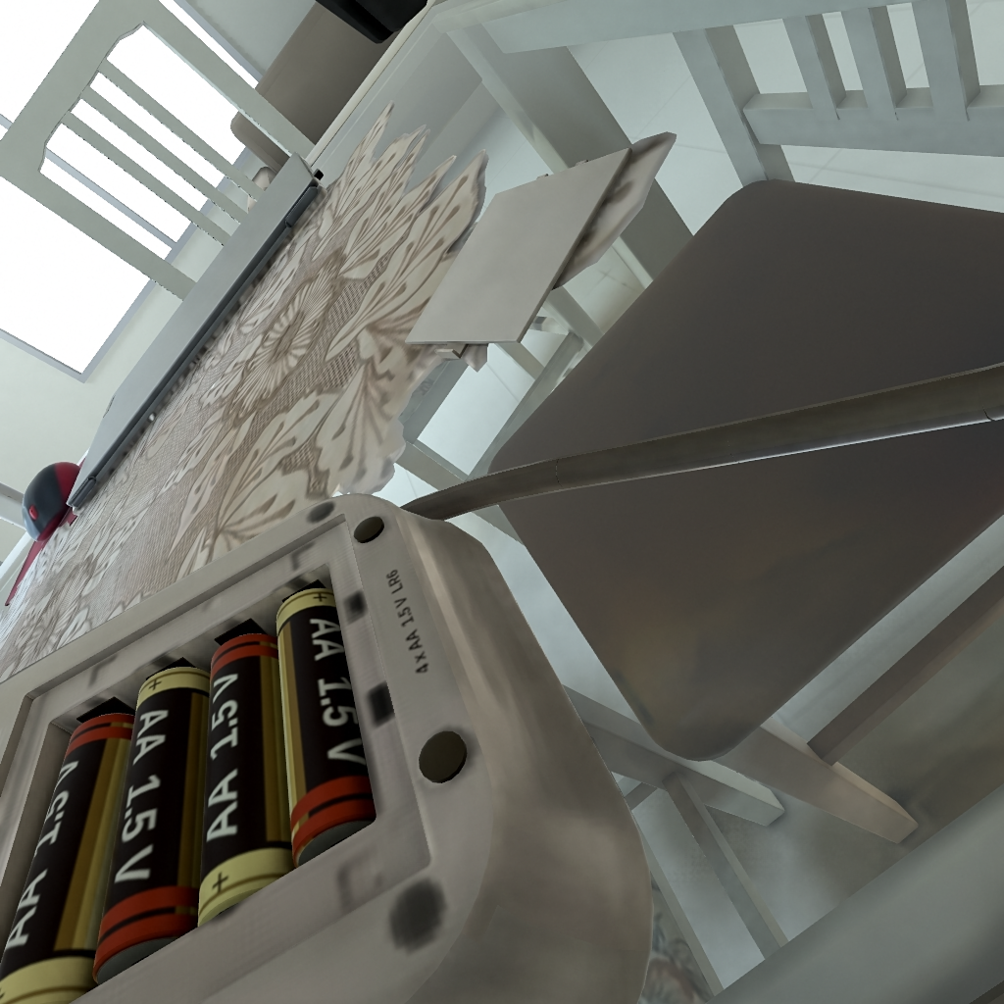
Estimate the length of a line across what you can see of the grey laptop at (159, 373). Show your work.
Actual span ≈ 37.3 cm
Endpoints: (68, 496), (312, 171)
Apparent span = sqrt((312 - 68)^2 + (496 - 171)^2) = 406 px
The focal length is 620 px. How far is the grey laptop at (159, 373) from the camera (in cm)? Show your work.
Depth = focal length * actual span / apparent span = 620 * 37.3 / 406 = 57.0 cm
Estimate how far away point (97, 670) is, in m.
0.123
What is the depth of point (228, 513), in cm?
28.4
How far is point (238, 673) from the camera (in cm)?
10.8
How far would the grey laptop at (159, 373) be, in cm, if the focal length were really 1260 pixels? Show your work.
Depth = focal length * actual span / apparent span = 1260 * 37.3 / 406 = 115.8 cm
